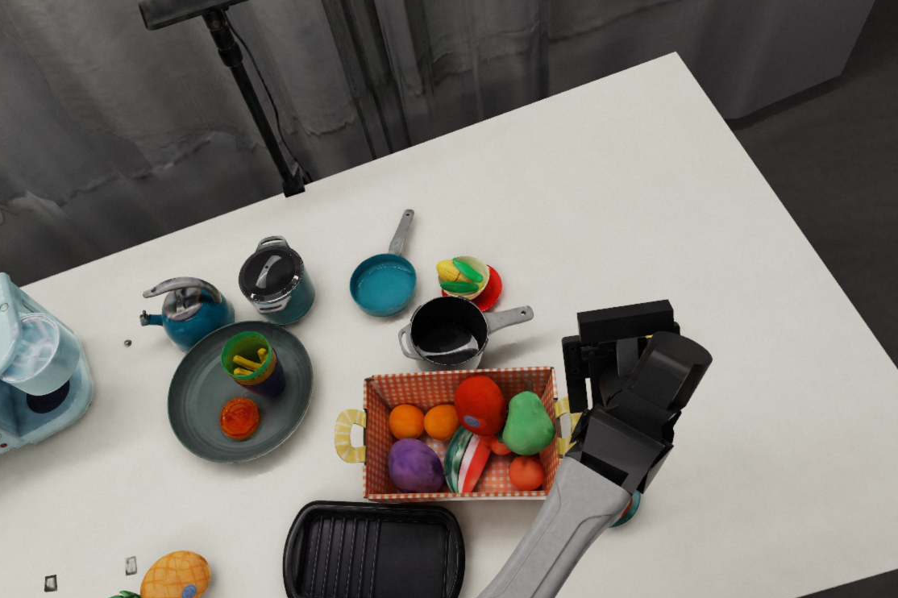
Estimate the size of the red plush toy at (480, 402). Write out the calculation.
Physical size ≈ 8.3 cm
Edges: (480, 375), (480, 436)
Size in the image = 436 − 375 = 61 px
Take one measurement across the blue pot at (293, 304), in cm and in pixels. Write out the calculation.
Physical size ≈ 10.4 cm
Edges: (262, 316), (311, 278)
Size in the image = √((311 − 262)² + (316 − 278)²) = 62 px
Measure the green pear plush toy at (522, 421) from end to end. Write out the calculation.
Physical size ≈ 7.9 cm
Edges: (511, 398), (537, 452)
Size in the image = √((537 − 511)² + (452 − 398)²) = 60 px
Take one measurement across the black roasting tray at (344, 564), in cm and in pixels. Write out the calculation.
Physical size ≈ 25.8 cm
Edges: (283, 555), (465, 565)
Size in the image = √((465 − 283)² + (565 − 555)²) = 182 px
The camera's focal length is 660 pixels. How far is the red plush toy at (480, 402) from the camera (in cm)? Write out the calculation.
Depth = focal length × physical size ÷ size in the image = 660 × 8.3 ÷ 61 = 89.8 cm
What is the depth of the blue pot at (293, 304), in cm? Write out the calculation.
Depth = focal length × physical size ÷ size in the image = 660 × 10.4 ÷ 62 = 110.7 cm
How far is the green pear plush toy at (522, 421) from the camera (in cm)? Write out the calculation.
Depth = focal length × physical size ÷ size in the image = 660 × 7.9 ÷ 60 = 86.9 cm
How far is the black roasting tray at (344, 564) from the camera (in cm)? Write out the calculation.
Depth = focal length × physical size ÷ size in the image = 660 × 25.8 ÷ 182 = 93.6 cm
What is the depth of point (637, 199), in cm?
110.1
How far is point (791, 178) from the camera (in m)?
1.91
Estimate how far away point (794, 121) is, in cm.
198.6
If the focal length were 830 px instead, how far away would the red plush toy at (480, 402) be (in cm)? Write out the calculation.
Depth = focal length × physical size ÷ size in the image = 830 × 8.3 ÷ 61 = 112.9 cm
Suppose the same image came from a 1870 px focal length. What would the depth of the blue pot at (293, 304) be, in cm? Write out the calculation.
Depth = focal length × physical size ÷ size in the image = 1870 × 10.4 ÷ 62 = 313.7 cm
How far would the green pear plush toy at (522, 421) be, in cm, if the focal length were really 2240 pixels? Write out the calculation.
Depth = focal length × physical size ÷ size in the image = 2240 × 7.9 ÷ 60 = 294.9 cm
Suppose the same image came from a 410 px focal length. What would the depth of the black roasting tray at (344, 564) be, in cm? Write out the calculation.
Depth = focal length × physical size ÷ size in the image = 410 × 25.8 ÷ 182 = 58.1 cm
